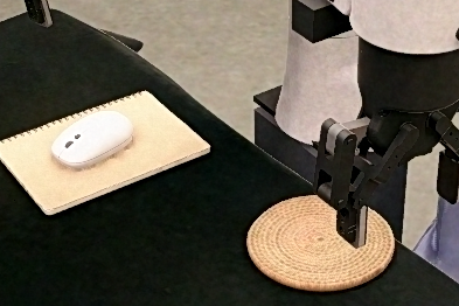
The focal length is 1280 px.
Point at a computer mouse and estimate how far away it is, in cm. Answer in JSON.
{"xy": [112, 136], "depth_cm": 149.4}
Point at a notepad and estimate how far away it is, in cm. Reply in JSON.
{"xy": [161, 152], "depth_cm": 151.3}
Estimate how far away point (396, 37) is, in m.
0.800
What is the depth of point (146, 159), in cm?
150.2
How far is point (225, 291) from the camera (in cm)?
133.9
